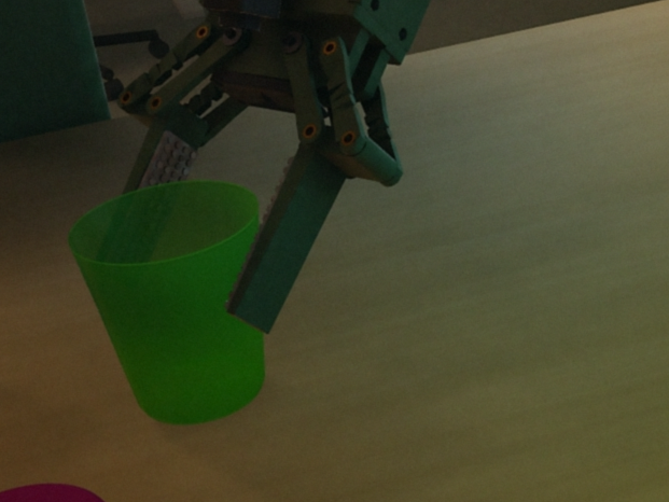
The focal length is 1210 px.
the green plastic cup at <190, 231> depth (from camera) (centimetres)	53
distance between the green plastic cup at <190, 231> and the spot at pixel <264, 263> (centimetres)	7
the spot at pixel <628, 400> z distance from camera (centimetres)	49
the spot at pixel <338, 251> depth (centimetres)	64
